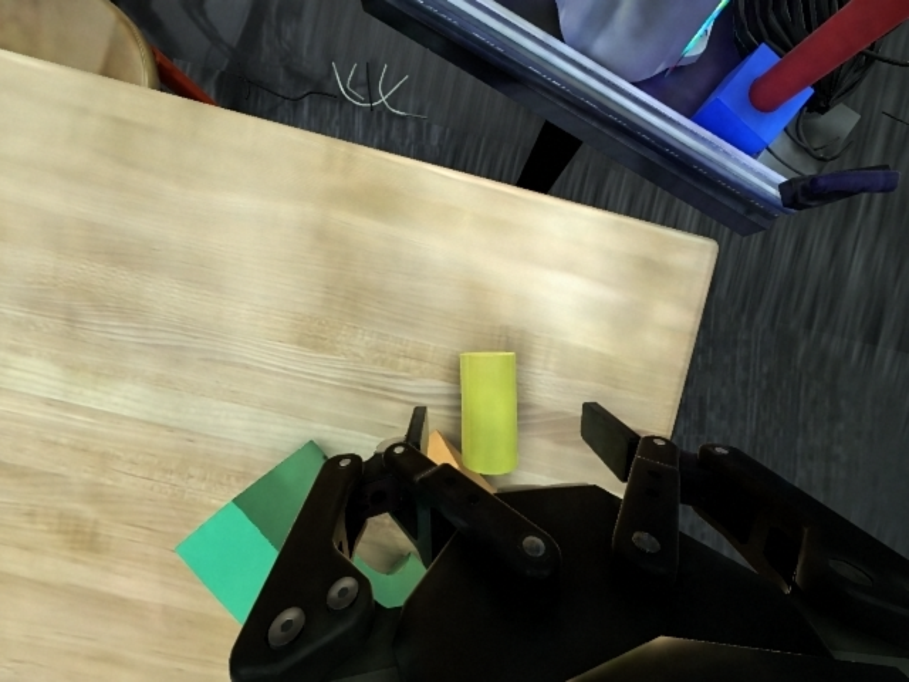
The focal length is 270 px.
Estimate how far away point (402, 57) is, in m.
1.164
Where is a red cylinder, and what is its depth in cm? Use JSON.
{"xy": [771, 90], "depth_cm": 26.3}
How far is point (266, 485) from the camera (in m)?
0.147
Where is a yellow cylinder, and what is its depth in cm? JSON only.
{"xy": [486, 381], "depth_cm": 16.7}
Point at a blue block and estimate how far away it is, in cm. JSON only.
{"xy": [722, 111], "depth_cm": 28.5}
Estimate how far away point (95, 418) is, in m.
0.197
